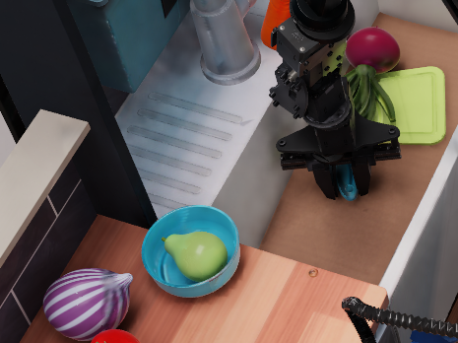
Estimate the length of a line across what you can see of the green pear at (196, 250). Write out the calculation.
Actual size ≈ 3.6 cm
Edges: (176, 264), (217, 236)
Size in the image = √((217 - 176)² + (264 - 236)²) = 50 px
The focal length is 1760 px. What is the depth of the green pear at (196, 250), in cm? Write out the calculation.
Depth = focal length × actual size / size in the image = 1760 × 3.6 / 50 = 126.7 cm
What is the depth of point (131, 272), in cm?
132.1
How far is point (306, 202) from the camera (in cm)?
146.9
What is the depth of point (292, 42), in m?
1.249
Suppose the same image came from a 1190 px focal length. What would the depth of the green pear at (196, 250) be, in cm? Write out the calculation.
Depth = focal length × actual size / size in the image = 1190 × 3.6 / 50 = 85.7 cm
